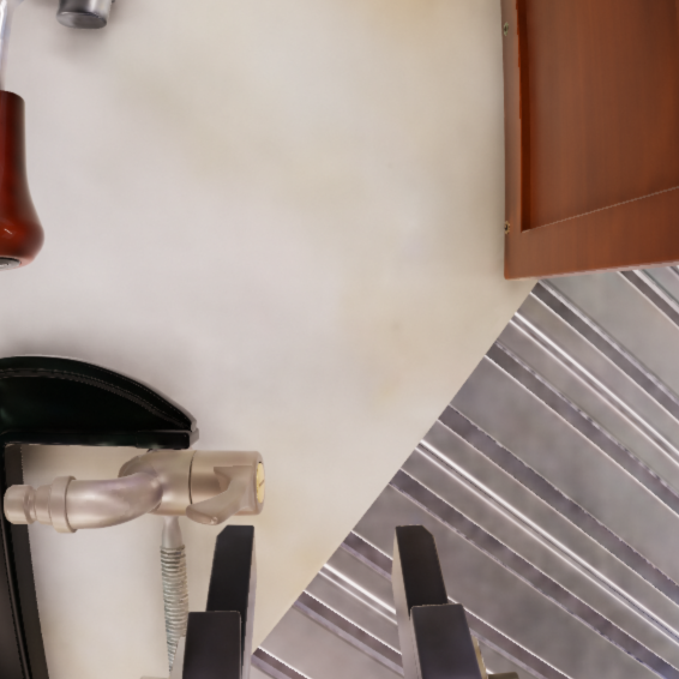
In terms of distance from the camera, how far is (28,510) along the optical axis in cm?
25.2

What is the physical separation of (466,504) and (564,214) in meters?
0.156

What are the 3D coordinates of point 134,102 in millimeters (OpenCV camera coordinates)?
(-100, -117, 343)

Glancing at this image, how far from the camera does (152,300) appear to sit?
1.141 ft

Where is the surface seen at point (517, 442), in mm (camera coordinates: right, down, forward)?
(91, 52, 367)

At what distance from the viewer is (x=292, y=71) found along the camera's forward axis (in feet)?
1.146

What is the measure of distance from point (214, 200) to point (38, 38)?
12.9 centimetres

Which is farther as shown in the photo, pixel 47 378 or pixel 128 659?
pixel 128 659

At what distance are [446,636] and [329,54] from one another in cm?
29.7

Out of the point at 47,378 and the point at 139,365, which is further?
the point at 139,365

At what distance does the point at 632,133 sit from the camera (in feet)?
0.754

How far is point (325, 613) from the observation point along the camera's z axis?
37.1 cm

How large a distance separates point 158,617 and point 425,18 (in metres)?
0.335

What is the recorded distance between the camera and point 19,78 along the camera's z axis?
0.337m

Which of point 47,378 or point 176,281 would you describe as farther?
point 176,281

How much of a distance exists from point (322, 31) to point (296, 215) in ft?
0.313

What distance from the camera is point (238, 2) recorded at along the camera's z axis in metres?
0.345

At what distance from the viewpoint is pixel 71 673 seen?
1.149 ft

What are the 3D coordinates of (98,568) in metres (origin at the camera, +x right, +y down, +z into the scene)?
(-0.122, 0.116, 0.350)

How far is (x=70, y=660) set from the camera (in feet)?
1.148

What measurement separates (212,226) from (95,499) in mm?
150
